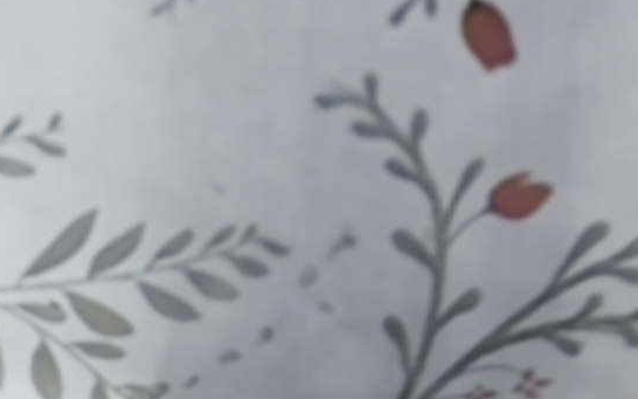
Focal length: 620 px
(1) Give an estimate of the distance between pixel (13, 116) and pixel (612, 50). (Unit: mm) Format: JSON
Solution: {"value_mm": 85}
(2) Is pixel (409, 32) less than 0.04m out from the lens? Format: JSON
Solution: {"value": false}
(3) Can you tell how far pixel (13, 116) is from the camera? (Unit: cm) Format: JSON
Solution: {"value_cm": 8.6}
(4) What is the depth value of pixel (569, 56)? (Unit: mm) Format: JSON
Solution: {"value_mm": 86}
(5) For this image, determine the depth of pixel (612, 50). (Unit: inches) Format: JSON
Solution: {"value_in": 3.4}
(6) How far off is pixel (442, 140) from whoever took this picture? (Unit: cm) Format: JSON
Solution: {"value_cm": 8.8}
